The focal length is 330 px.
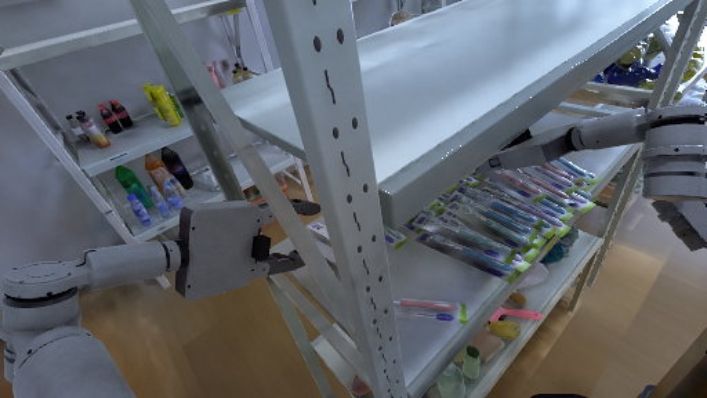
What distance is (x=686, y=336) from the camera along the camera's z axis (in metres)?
1.457

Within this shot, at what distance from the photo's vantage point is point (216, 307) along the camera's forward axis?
2001 millimetres

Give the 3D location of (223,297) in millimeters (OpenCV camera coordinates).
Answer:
(-806, 610, 2052)

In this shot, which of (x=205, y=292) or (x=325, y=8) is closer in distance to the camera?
(x=325, y=8)

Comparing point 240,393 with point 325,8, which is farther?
point 240,393

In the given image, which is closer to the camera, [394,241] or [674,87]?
[394,241]

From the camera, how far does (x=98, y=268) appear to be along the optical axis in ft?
1.360

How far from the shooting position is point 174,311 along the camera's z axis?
6.651 feet

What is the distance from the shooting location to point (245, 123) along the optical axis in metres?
0.523

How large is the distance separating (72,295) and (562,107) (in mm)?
1431

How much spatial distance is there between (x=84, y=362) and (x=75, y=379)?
0.021 meters

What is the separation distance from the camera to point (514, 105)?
0.399 metres

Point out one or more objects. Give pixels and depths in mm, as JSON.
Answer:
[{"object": "toothbrush packet", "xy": [504, 252], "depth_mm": 715}]

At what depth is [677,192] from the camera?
1.462ft

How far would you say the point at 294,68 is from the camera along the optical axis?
0.662ft

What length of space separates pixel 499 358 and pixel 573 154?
2.171ft

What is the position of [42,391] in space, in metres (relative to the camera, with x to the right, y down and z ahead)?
(-0.262, 0.162, 0.279)

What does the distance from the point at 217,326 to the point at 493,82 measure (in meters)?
1.943
